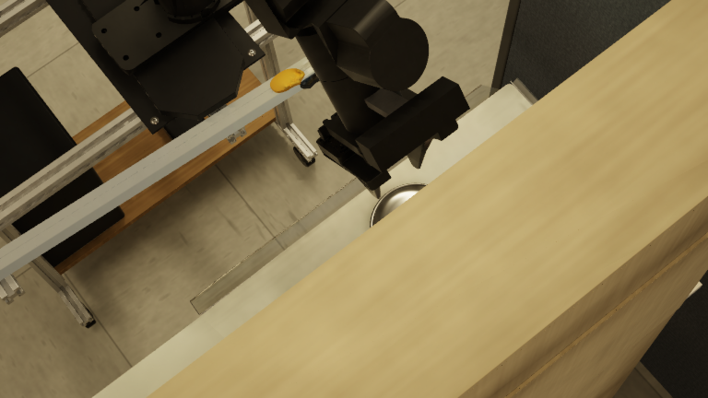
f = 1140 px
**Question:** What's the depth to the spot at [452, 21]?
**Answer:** ~6.5 ft

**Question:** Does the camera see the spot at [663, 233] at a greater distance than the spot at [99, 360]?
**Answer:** no

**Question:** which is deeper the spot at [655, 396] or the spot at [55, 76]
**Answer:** the spot at [55, 76]

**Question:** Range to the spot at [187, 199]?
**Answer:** ~6.2 ft

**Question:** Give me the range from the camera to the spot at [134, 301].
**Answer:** ~6.0 ft

